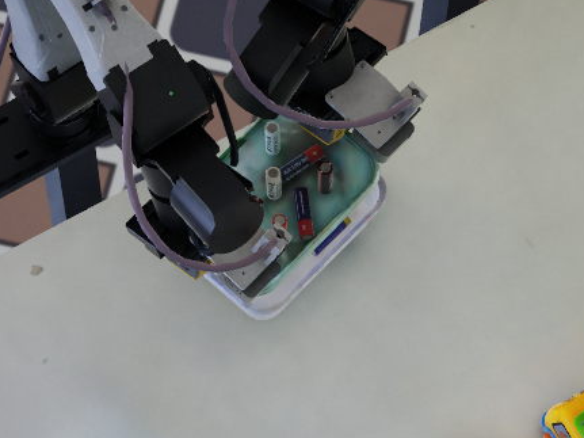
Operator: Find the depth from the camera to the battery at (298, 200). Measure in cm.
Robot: 250
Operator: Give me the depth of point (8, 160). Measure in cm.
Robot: 259
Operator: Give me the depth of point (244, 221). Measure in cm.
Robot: 230
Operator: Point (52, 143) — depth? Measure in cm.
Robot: 260
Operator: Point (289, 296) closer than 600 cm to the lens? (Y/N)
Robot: Y
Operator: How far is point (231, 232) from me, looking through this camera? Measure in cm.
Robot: 229
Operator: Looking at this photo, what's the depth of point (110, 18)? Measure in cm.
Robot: 225
